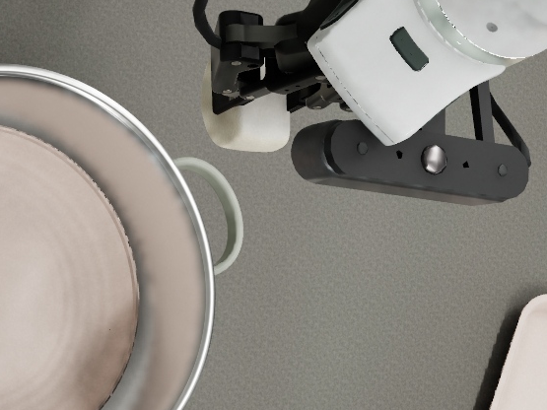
In this image, the depth of the point at <515, 51> is roughly 888mm.
The point at <442, 200> sits 966mm from the camera.
Out of the point at <386, 227> and the point at <360, 165>, closest to the camera is the point at <360, 165>.
Looking through the camera, the point at <44, 200> is about 1183mm away.
The real-world distance between the point at <252, 8> and the point at <142, 82> is approximately 111mm.
